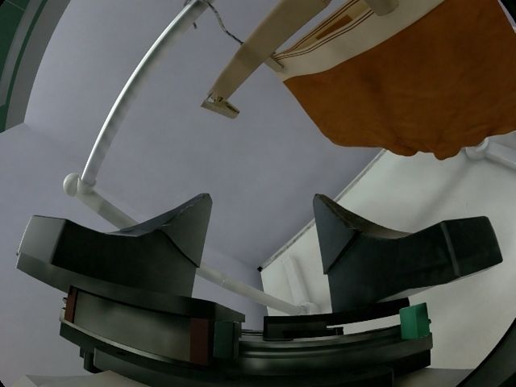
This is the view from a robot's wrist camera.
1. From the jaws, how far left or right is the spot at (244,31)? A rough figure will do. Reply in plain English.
That's 4 centimeters to the left.
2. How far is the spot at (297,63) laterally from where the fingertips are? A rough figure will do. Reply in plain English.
5 centimeters to the right, roughly.
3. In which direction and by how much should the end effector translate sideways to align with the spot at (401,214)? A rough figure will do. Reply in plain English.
About 30 centimeters to the right.
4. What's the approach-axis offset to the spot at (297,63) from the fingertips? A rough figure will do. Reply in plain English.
The spot at (297,63) is 22 centimeters ahead.
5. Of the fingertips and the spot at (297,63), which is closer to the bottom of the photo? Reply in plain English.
The fingertips are nearer the bottom of the photo than the spot at (297,63).
